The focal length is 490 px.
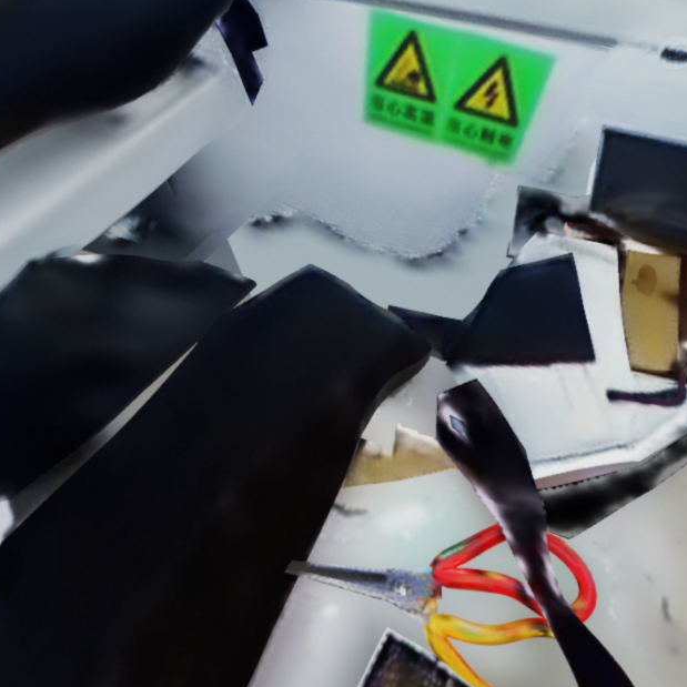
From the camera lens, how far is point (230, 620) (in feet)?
1.04

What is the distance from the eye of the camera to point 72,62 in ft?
1.15

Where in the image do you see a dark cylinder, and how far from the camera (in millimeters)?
(107,21), 355 millimeters

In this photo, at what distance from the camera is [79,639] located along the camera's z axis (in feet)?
0.96

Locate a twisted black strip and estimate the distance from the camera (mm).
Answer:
(515, 504), 327 mm

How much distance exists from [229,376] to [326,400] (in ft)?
0.23

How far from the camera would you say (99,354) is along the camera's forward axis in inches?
15.40

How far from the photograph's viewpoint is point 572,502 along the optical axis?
33.4 cm

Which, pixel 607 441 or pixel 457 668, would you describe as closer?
pixel 457 668

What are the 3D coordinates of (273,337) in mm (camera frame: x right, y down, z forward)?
(-48, -4, 342)

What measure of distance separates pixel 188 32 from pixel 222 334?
261 millimetres

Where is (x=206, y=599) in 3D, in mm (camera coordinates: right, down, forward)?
(-82, 154, 310)

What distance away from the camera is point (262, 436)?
322 mm

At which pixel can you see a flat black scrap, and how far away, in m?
(128, 326), 0.402 m

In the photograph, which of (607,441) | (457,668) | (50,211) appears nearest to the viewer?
(457,668)

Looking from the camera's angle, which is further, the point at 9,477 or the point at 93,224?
the point at 93,224

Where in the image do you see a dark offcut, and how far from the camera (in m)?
(517, 290), 0.415 m

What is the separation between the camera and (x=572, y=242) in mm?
425

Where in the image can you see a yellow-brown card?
[642, 332]

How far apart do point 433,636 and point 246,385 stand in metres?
0.19

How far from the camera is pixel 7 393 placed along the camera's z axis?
0.38 meters

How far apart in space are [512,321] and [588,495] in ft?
0.48
